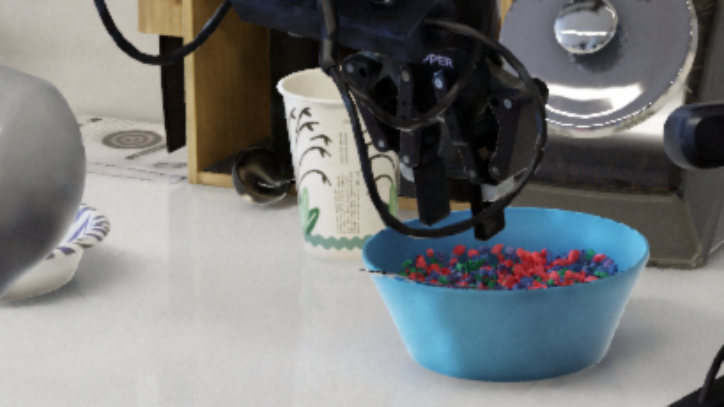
range to the blue bowl near (438,314): 2.38 m
the point at (245,354) depth from viewpoint: 2.47 m
lens-to-point at (615,310) distance: 2.41 m
